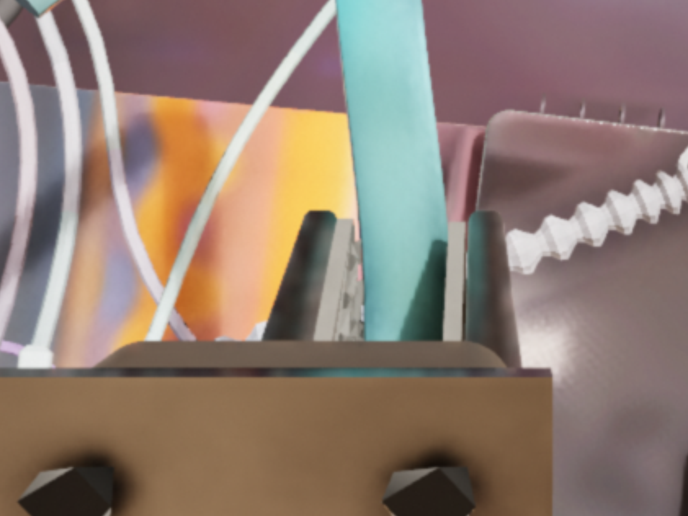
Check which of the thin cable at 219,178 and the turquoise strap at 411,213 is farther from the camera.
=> That's the thin cable.
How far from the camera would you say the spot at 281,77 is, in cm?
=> Its depth is about 33 cm.
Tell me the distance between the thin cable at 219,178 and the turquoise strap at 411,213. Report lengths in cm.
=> The distance is about 15 cm.
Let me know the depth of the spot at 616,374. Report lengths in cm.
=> Depth: 30 cm.
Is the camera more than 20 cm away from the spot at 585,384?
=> yes
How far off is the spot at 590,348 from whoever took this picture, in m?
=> Around 0.30 m.
